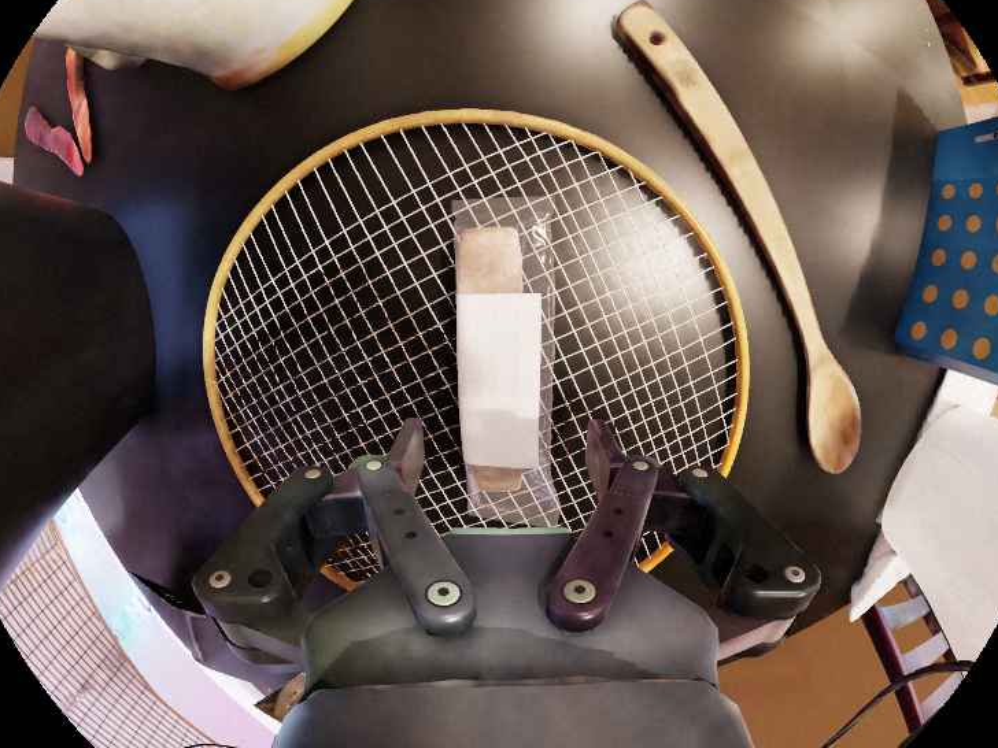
Operator: What's the left-right separation from the fingertips to the badminton racket at pixel (473,117)?
Robot: 13 mm to the left
Operator: Does the hand's line of travel pass pixel (664,211) at a distance of 50 mm or less?
Robot: no
Operator: How far away does pixel (775,170) sit from the point where this was shot?
Robot: ~154 mm
